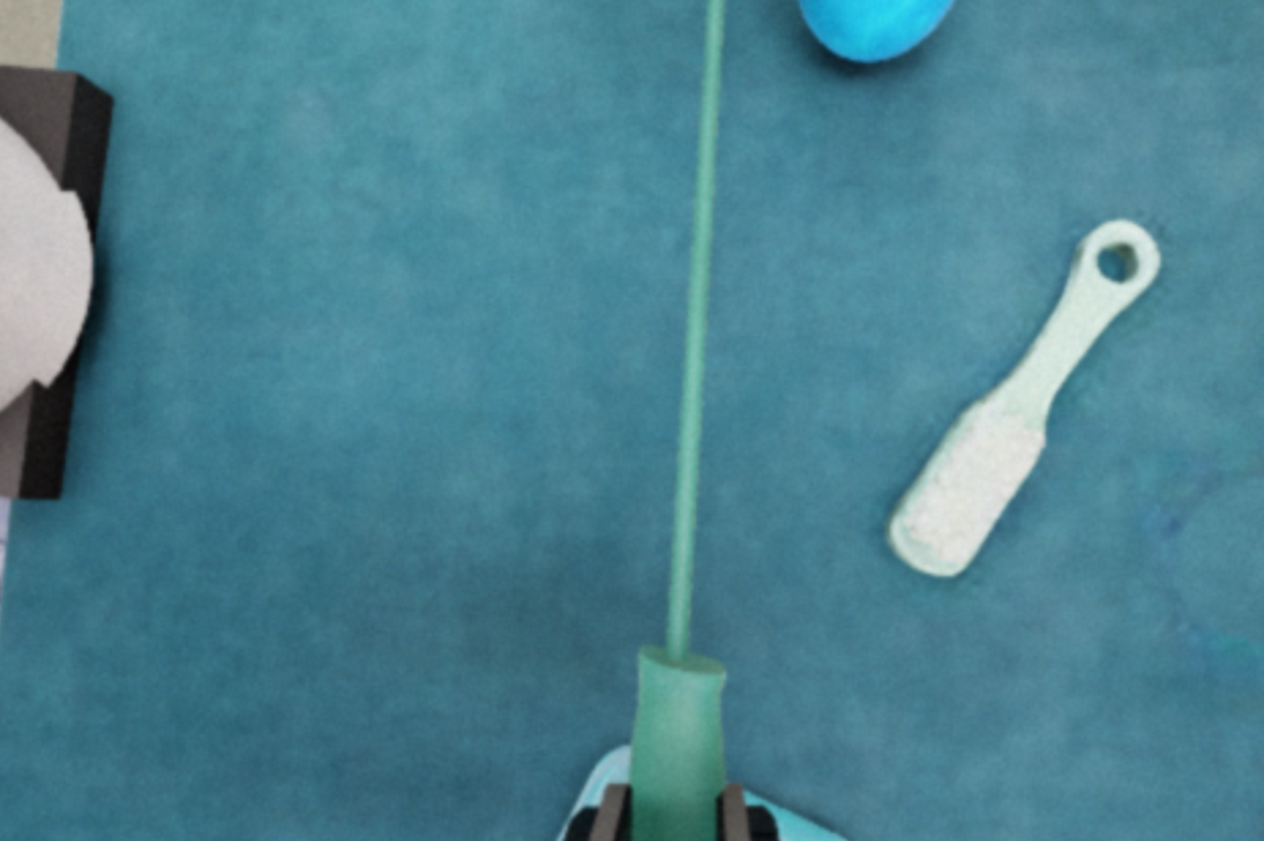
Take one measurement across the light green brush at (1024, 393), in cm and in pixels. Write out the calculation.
Actual size ≈ 16.3 cm
Edge pixels: (911, 564), (1136, 226)
Size in the image = sqrt((1136 - 911)^2 + (564 - 226)^2) = 406 px
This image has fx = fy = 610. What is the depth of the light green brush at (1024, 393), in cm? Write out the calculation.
Depth = focal length * actual size / size in the image = 610 * 16.3 / 406 = 24.5 cm
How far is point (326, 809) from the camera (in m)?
0.246
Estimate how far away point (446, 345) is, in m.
0.253
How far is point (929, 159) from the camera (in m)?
0.256
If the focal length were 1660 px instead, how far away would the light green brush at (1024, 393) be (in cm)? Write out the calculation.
Depth = focal length * actual size / size in the image = 1660 * 16.3 / 406 = 66.6 cm
